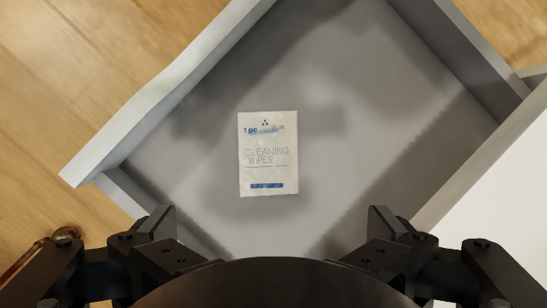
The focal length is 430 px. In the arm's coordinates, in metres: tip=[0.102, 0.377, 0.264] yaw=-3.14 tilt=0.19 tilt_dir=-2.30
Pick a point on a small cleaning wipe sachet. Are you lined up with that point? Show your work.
Small cleaning wipe sachet: pixel (262, 160)
Where the gripper would land: (242, 177)
Error right in the picture ≈ 0.020 m
Error up in the picture ≈ 0.016 m
Picture right, in the arm's axes = (cos(yaw), sin(yaw)) = (cos(-3.14), sin(-3.14)) = (-1.000, -0.002)
Picture up, in the arm's axes = (-sin(yaw), cos(yaw)) = (0.002, -1.000)
Move = error right * picture right + error up * picture up = 0.020 * (-1.000, -0.002) + 0.016 * (0.002, -1.000) = (-0.020, -0.016) m
Goal = tip + move = (0.102, 0.377) + (-0.020, -0.016) = (0.082, 0.361) m
Length of the move = sqrt((-0.020)^2 + (-0.016)^2) = 0.026 m
Lined up (within 0.02 m)? 0.026 >= 0.02, so no
